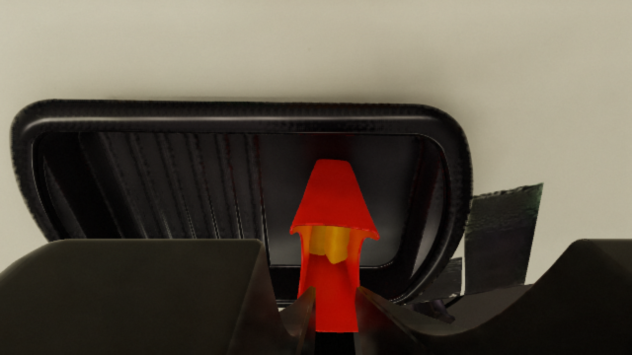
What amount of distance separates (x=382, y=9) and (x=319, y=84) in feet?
0.15

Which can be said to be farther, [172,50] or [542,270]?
[542,270]

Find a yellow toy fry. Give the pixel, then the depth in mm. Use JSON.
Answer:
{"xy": [318, 230], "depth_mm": 175}

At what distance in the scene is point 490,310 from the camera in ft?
5.01

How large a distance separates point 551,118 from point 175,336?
0.21 meters

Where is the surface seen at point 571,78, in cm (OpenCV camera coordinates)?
(13.8, -5.4, 15.7)

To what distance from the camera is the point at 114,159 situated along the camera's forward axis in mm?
179

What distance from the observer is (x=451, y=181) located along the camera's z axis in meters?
0.15

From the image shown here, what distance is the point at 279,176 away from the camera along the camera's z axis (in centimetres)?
18.6

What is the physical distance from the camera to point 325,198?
0.449 feet

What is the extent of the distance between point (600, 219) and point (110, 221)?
13.70 inches

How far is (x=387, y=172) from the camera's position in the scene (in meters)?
0.18

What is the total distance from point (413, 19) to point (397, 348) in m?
0.14

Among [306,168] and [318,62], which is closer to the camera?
[318,62]

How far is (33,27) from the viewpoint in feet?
0.47

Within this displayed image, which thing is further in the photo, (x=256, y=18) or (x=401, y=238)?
(x=401, y=238)

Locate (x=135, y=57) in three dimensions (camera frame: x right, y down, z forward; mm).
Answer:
(-94, -63, 152)

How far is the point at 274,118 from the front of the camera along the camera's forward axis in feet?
0.45
